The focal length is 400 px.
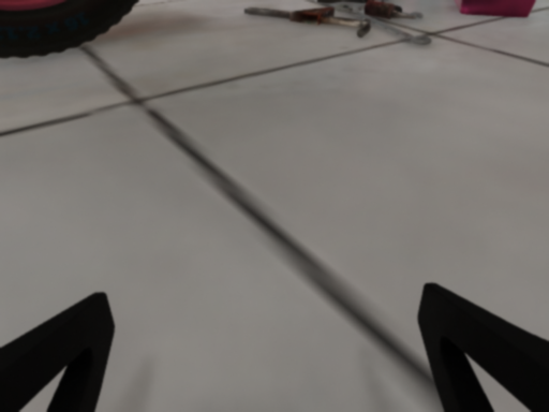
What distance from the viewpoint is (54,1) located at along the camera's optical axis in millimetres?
491

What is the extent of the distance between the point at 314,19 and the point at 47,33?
382 millimetres

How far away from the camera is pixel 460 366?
0.101 metres

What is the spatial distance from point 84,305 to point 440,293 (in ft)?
0.296

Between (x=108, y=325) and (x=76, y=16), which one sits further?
(x=76, y=16)

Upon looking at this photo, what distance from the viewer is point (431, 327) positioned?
0.109 meters

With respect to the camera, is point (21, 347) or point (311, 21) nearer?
point (21, 347)

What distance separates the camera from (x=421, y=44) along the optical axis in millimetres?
552

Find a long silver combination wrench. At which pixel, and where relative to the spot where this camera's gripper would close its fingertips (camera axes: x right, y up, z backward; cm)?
(423,41), offset (20.5, 25.3, -43.3)

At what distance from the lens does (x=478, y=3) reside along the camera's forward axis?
686 mm

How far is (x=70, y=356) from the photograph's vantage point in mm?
91

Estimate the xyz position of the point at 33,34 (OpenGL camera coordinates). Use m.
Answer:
(-0.292, 0.208, -0.488)

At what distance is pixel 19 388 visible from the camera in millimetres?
74

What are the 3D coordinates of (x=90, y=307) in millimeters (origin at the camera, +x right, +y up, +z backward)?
(-46, -26, -101)

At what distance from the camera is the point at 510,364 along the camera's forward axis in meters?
0.076

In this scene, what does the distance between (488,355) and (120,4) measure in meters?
0.599

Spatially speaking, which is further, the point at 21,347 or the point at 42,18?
the point at 42,18

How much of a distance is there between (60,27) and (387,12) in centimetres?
48.9
